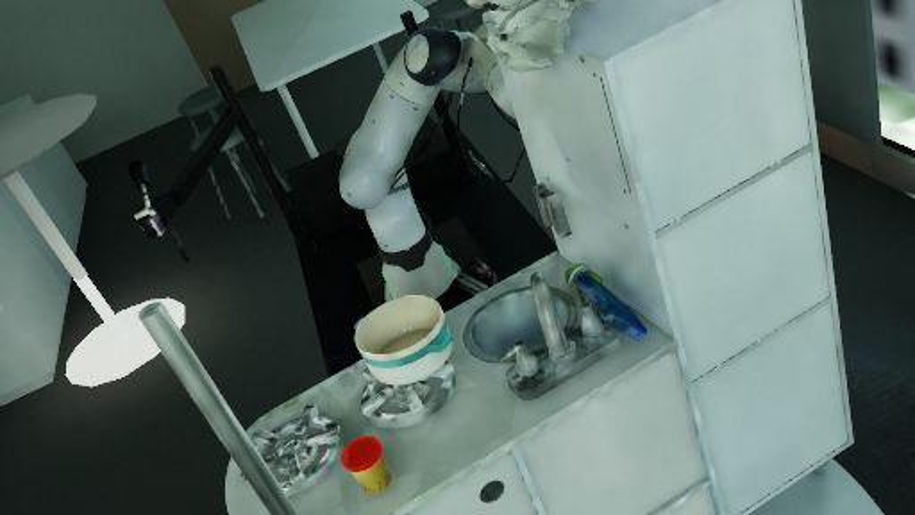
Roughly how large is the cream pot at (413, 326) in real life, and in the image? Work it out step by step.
True size ≈ 11.7 cm
Edge pixels: (364, 360), (444, 320)
Size in the image = √((444 − 364)² + (360 − 320)²) = 89 px
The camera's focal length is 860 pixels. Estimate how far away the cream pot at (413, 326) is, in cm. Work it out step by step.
Depth = focal length × true size ÷ size in the image = 860 × 11.7 ÷ 89 = 113.1 cm
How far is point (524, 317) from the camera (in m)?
1.274
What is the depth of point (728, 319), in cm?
111.2
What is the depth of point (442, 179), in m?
2.482
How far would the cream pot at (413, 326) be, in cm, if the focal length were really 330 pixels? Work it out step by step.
Depth = focal length × true size ÷ size in the image = 330 × 11.7 ÷ 89 = 43.4 cm
